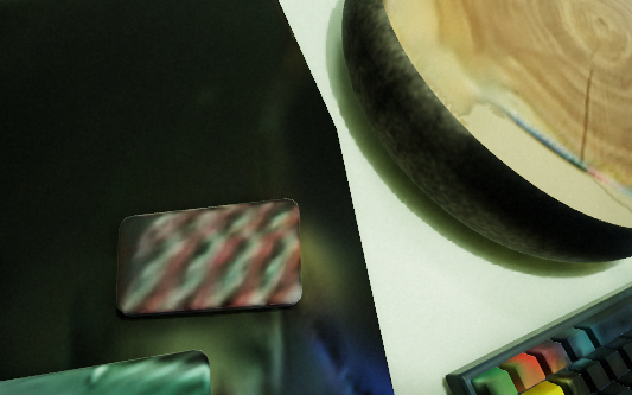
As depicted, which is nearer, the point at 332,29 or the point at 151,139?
the point at 151,139

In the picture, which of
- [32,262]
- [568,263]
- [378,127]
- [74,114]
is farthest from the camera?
[568,263]

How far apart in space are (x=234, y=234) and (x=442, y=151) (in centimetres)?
14.6

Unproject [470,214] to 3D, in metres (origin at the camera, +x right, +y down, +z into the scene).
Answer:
(0.109, 0.012, 0.268)

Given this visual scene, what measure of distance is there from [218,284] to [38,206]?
116 millimetres

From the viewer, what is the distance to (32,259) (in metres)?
0.197

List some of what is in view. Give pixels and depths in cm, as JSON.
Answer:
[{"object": "striped case", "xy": [261, 263], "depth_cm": 22.0}]

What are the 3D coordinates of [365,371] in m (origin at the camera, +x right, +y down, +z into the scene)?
(0.030, 0.106, 0.223)

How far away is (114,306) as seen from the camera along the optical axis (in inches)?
7.82

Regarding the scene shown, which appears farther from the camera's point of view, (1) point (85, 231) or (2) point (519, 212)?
(2) point (519, 212)

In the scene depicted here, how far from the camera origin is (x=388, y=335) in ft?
0.787

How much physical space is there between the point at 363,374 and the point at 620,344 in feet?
0.591

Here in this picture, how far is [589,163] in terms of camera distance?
26.0 centimetres

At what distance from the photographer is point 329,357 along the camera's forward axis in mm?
220

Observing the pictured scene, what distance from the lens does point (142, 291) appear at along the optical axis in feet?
0.637

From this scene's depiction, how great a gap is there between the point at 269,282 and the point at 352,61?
0.611ft

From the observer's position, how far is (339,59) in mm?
341

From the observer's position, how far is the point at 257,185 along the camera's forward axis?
0.845 feet
